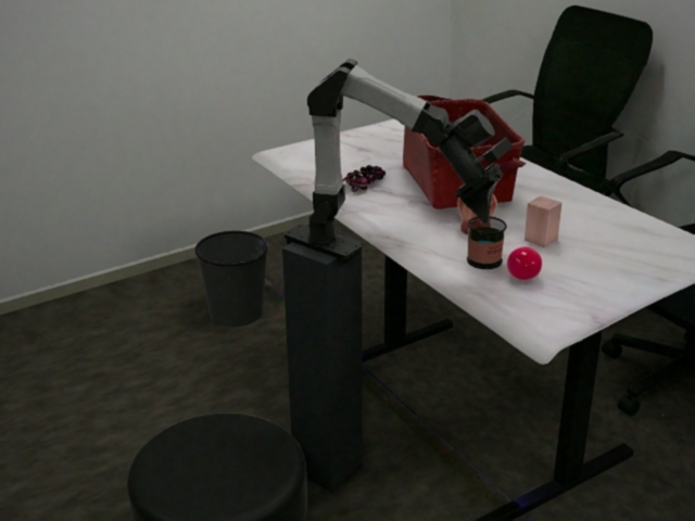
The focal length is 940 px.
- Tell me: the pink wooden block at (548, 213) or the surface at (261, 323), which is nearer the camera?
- The pink wooden block at (548, 213)
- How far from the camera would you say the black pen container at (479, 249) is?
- 2.18 m
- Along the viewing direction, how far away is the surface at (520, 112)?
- 3.80 m
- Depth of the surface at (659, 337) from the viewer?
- 3.24 m
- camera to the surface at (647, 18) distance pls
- 3.14 m
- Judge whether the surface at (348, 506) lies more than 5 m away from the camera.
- No
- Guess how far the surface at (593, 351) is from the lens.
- 2.37 m
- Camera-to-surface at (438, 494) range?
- 2.57 m
